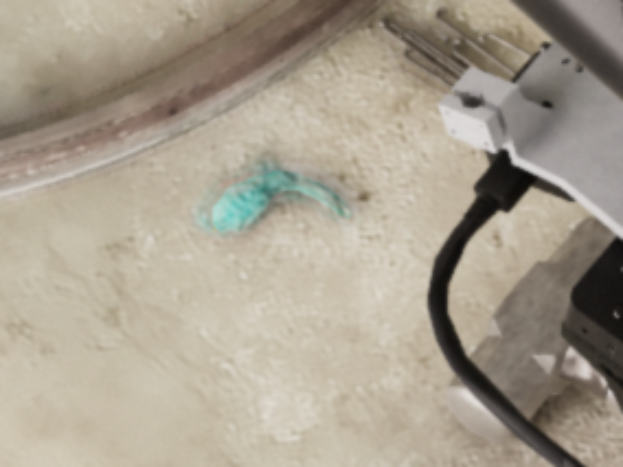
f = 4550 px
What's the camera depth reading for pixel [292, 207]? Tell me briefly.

1.6 m or so.

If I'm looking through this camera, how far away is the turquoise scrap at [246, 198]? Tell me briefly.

It's roughly 1.6 m from the lens.

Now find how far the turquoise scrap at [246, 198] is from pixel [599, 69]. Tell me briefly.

roughly 0.3 m

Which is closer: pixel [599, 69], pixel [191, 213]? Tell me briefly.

pixel [599, 69]

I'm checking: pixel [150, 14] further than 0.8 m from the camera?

yep

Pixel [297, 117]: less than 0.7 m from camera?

nope

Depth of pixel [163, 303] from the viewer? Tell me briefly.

Its depth is about 1.6 m.

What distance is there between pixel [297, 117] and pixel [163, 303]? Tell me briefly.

Roughly 0.1 m in a straight line.

